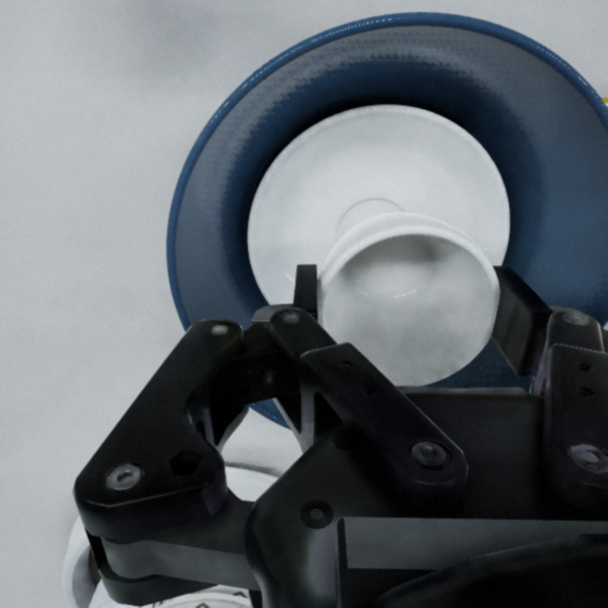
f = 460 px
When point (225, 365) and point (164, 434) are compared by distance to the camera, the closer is point (164, 434).
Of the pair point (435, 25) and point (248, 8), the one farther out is point (248, 8).
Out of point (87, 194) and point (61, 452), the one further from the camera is point (61, 452).
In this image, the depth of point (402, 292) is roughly 20.1 cm.
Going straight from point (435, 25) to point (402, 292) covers 10.0 cm.
